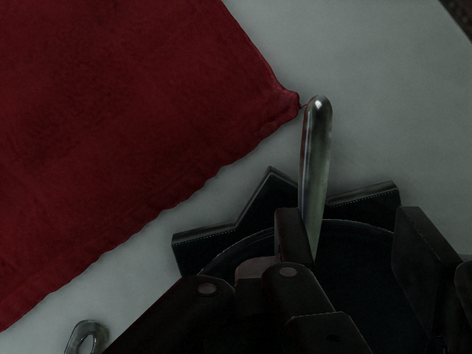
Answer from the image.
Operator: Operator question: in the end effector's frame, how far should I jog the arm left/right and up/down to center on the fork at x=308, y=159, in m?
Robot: Move the gripper 0.008 meters left and 0.016 meters up.
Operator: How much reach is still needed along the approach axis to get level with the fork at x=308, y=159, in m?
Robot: Still 0.027 meters.
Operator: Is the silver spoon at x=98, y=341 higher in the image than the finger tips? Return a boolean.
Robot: False.
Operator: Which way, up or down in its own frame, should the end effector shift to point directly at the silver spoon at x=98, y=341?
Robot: In the gripper's own frame, pointing straight at the silver spoon at x=98, y=341 requires the gripper to move down.
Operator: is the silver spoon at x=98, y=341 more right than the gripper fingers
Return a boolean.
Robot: false
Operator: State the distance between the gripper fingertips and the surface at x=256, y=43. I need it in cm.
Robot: About 9.1 centimeters.
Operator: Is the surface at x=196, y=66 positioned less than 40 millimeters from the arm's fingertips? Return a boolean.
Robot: false
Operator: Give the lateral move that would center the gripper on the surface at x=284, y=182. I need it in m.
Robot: Roughly 0.013 meters left.
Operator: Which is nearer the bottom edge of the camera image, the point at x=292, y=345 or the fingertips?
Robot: The point at x=292, y=345 is nearer the bottom of the camera image than the fingertips.
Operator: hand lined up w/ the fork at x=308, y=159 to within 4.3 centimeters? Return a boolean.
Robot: true
